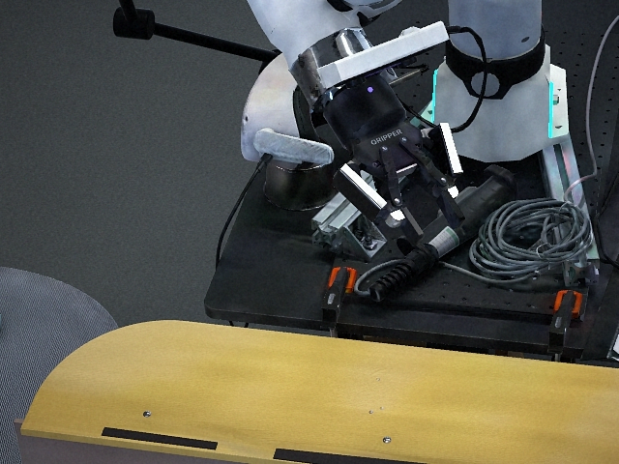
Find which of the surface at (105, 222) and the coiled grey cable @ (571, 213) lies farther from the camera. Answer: surface at (105, 222)
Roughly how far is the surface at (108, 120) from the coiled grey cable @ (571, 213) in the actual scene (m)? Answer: 1.68
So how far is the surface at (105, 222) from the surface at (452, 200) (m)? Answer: 1.71
